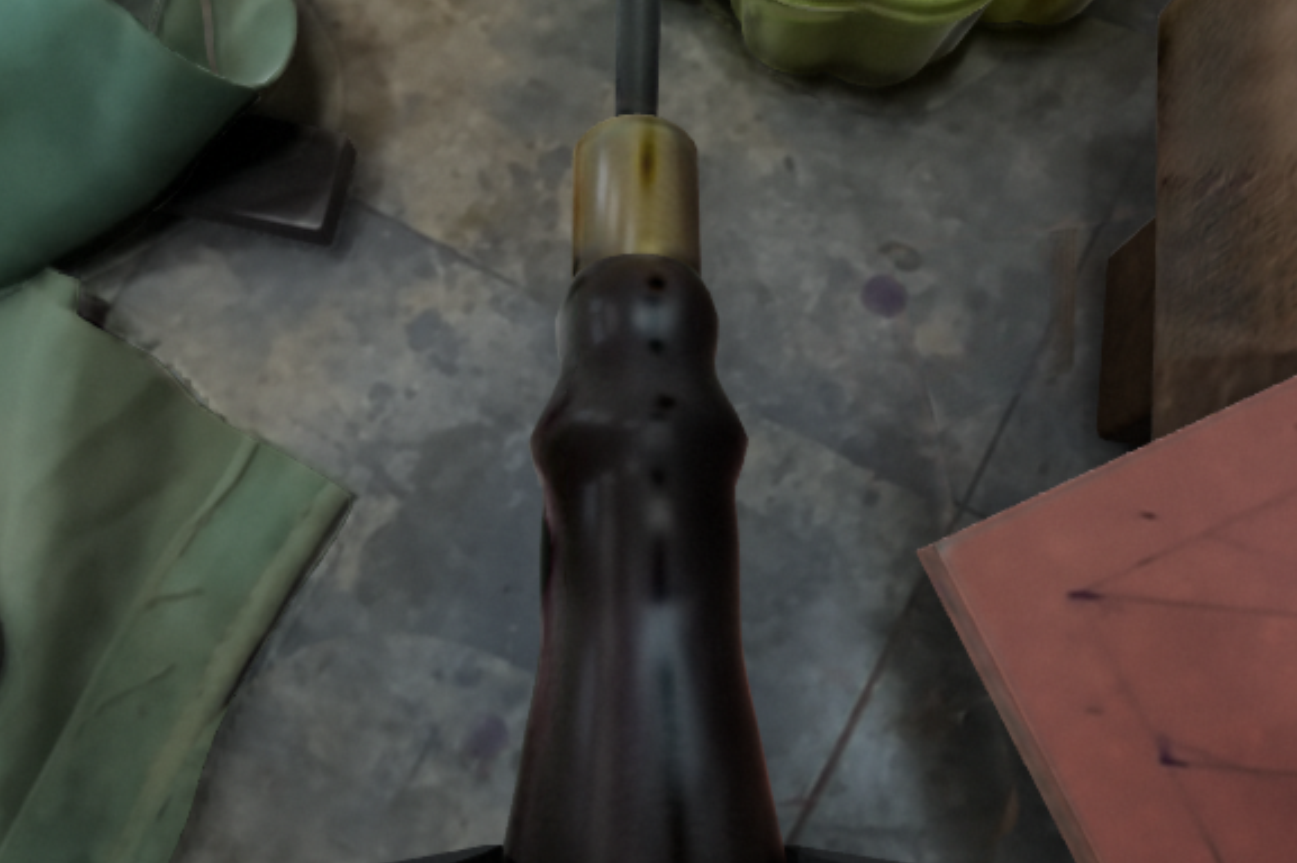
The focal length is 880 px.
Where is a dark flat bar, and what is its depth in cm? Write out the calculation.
Location: (282, 171)
Edges: (246, 228), (269, 117)
Apparent span = sqrt((269 - 246)^2 + (228 - 117)^2) = 113 px
True span ≈ 4.3 cm
Depth = focal length * true span / apparent span = 880 * 4.3 / 113 = 33.5 cm
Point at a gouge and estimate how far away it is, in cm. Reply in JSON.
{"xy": [661, 792], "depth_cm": 9.1}
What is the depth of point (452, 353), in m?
0.333
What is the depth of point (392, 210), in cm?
34.0
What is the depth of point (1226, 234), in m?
0.234
